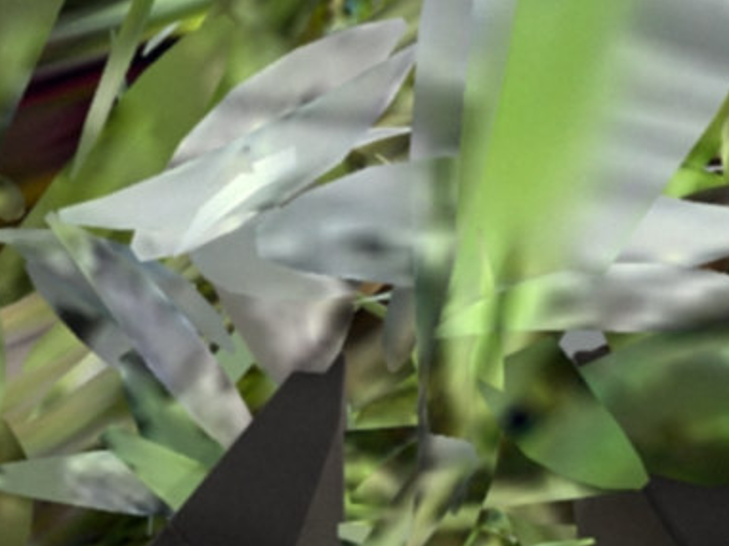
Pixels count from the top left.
What's the depth to the spot at <434, 472>?
approx. 3.6 in

Which is closest to the camera between the spot at <166, 415> and the spot at <499, 121>?
the spot at <499, 121>

Say how much deeper the spot at <178, 495> sits than the spot at <474, 199>.
approx. 0.9 in

Estimate how far from the lens the spot at <323, 134> is.
approx. 3.5 in

What distance separates the spot at <166, 415> from the spot at <499, 121>?
approx. 1.9 in

What is the depth value of the spot at <468, 285>?
approx. 3.3 in

Could you tell me how far apart the spot at <178, 495> and the spot at <474, 199> really are?
approx. 1.7 in

